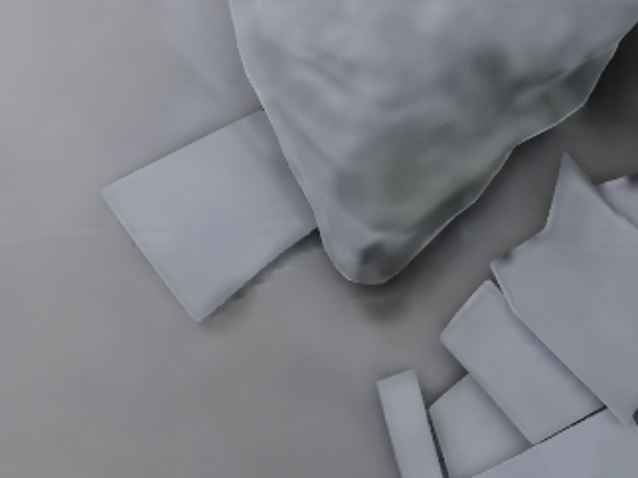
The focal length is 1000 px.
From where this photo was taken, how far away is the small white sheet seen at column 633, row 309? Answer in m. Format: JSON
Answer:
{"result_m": 0.641}
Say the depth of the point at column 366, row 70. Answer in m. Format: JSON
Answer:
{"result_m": 0.601}
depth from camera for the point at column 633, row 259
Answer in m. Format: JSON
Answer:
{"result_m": 0.642}
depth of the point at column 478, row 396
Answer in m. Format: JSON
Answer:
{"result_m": 0.674}
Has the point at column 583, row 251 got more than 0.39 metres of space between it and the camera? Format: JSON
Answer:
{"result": true}
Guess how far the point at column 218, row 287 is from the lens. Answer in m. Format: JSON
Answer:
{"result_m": 0.714}
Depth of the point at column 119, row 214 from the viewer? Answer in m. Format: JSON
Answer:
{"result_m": 0.731}
